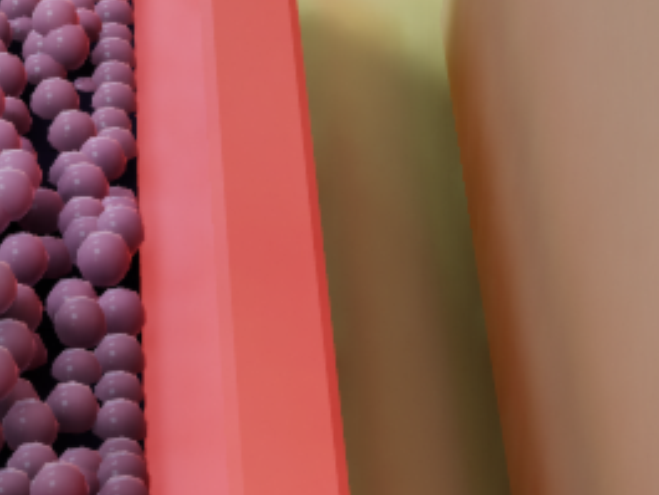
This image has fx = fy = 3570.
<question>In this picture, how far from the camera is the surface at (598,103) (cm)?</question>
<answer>33.5cm.</answer>
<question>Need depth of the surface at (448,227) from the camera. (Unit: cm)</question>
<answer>41.6cm.</answer>
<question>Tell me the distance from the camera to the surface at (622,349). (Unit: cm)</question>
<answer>31.5cm.</answer>
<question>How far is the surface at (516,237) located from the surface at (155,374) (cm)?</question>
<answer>5.1cm.</answer>
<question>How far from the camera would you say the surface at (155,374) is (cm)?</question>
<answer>34.9cm.</answer>
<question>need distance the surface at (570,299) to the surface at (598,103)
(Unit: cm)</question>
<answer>2.0cm.</answer>
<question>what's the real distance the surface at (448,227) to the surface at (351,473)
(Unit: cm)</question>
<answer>5.2cm.</answer>
